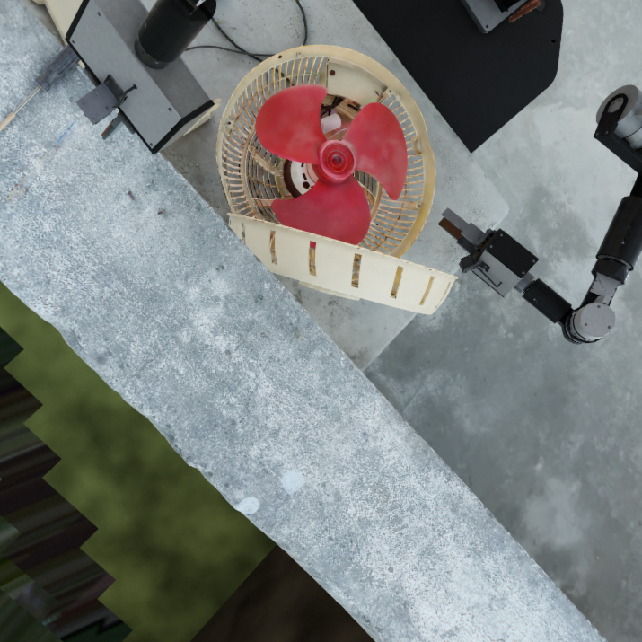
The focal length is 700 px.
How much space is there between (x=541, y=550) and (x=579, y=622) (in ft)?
3.072

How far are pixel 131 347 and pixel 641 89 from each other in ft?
5.700

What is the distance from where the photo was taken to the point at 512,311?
1926 mm

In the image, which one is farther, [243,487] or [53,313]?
[243,487]

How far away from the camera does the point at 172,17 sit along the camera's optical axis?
57.2 centimetres

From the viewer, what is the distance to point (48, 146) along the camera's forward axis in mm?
837

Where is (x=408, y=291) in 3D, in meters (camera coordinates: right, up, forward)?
(0.126, 0.043, 1.015)

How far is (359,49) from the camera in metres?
1.344

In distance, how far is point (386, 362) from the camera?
182.3 centimetres

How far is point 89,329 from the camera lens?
0.866 m

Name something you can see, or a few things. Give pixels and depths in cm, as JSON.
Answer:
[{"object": "black handled screwdriver", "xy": [52, 71], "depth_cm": 81.4}]

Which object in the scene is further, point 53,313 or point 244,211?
point 244,211

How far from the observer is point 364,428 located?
98.5 centimetres

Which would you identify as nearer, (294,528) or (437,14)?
(294,528)

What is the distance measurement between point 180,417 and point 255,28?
0.761m

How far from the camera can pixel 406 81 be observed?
1.379 metres

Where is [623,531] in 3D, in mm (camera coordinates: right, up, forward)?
(879, -611, 2089)

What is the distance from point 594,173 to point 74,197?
1567 millimetres
